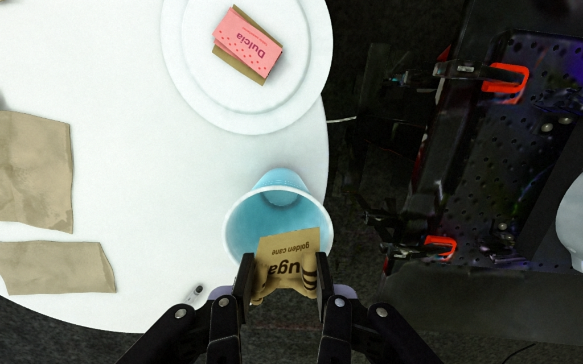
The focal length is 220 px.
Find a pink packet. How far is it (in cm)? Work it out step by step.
Pixel: (259, 53)
Opposite edges: (237, 56), (258, 30)
Apparent span = √((258 - 237)² + (56 - 30)²) = 33 px
Real span ≈ 3.2 cm
Distance from the camera = focal length · real span / apparent span = 220 · 3.2 / 33 = 21.3 cm
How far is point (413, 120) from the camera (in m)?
0.849
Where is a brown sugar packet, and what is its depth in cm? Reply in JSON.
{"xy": [225, 58], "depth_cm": 23.3}
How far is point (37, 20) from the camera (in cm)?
23.3
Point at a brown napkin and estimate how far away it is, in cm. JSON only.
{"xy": [38, 269], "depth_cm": 33.3}
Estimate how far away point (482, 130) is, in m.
0.267
